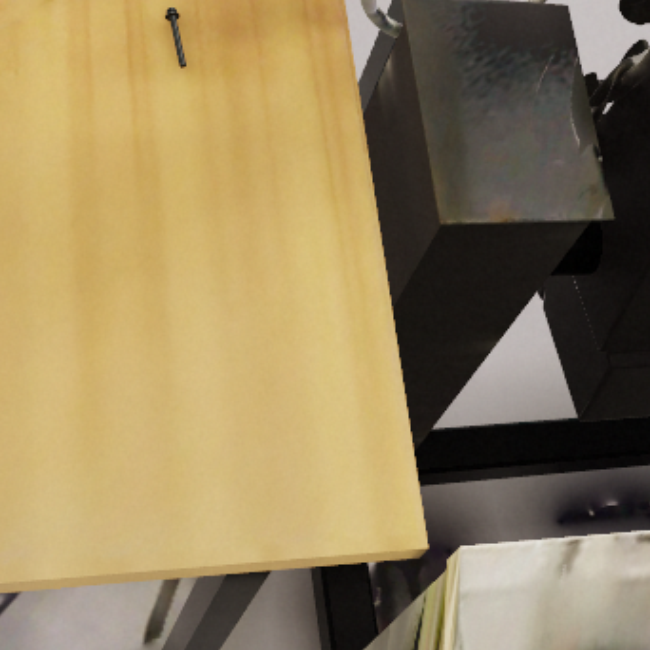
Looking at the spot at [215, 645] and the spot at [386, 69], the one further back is the spot at [215, 645].
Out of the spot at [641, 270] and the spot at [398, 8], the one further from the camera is the spot at [398, 8].
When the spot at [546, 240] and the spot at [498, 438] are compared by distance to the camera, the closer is the spot at [546, 240].
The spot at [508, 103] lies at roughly 1.10 metres from the camera.
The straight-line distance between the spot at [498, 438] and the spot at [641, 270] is 0.56 metres.
